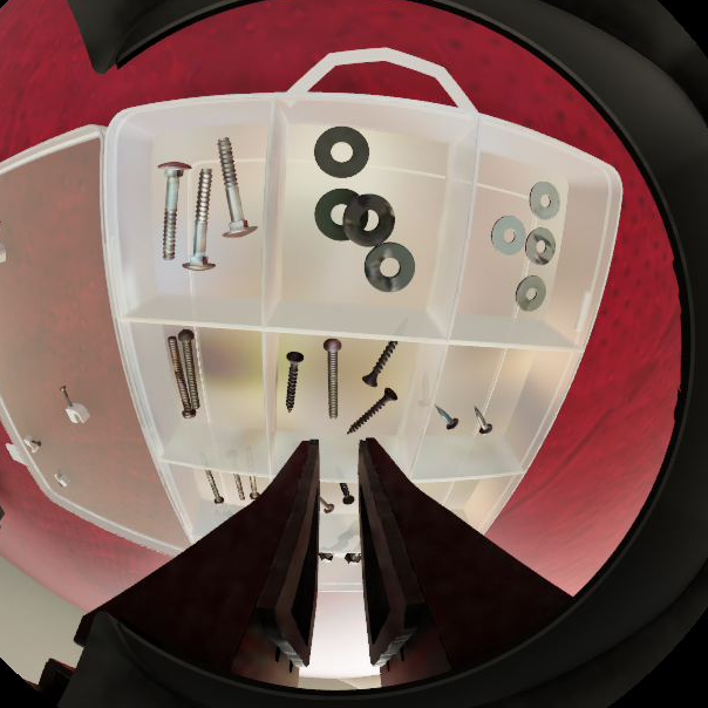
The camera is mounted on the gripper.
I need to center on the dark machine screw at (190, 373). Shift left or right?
Left
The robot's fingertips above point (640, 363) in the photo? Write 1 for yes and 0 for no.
0
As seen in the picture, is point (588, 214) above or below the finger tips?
Above
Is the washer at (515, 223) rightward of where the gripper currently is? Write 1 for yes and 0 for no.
1
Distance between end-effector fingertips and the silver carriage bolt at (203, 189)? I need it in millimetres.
~92 millimetres
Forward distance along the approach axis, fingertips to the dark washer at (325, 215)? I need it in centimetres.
~2.6 centimetres
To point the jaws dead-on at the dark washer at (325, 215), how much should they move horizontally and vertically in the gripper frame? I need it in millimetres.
4 millimetres to the left / 69 millimetres up
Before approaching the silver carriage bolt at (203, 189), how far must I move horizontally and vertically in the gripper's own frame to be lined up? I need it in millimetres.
41 millimetres to the left / 79 millimetres up
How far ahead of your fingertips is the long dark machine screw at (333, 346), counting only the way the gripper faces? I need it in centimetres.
~2.3 centimetres
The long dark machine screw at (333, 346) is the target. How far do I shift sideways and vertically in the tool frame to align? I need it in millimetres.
2 millimetres to the left / 27 millimetres up
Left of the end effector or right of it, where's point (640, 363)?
Right
